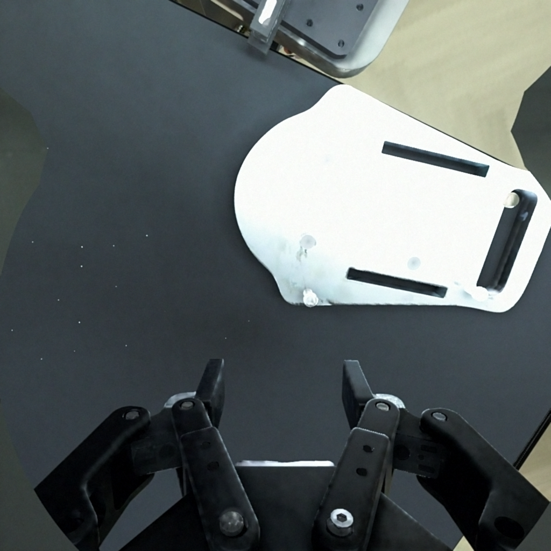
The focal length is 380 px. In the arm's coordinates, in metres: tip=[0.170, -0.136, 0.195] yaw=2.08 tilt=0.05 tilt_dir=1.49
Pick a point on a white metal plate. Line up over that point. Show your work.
White metal plate: pixel (342, 213)
Going straight down, the gripper lands at: (271, 277)
Offset right in the picture ~ 0.061 m
Offset up in the picture ~ 0.062 m
Picture right, in the arm's axes = (cos(yaw), sin(yaw)) = (cos(2.08), sin(2.08)) = (-0.487, 0.873)
Picture up, in the arm's axes = (-sin(yaw), cos(yaw)) = (-0.873, -0.487)
Move = offset right * picture right + offset up * picture up = 0.061 * (-0.487, 0.873) + 0.062 * (-0.873, -0.487) = (-0.084, 0.023) m
Goal = tip + move = (0.170, -0.136) + (-0.084, 0.023) = (0.086, -0.113) m
Length of the move = sqrt((-0.084)**2 + 0.023**2) = 0.087 m
Lined up before moving (within 0.02 m)? 0.087 >= 0.02, so no
